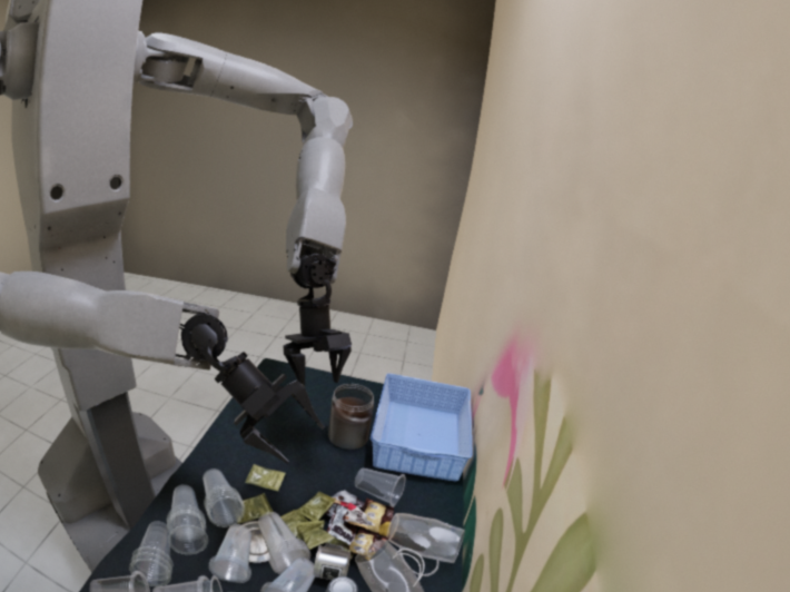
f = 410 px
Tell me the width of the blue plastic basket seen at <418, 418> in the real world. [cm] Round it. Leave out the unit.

21

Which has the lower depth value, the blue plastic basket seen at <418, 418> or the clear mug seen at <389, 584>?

clear mug

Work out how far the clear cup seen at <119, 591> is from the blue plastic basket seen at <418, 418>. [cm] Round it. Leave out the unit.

76

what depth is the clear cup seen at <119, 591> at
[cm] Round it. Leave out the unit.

45

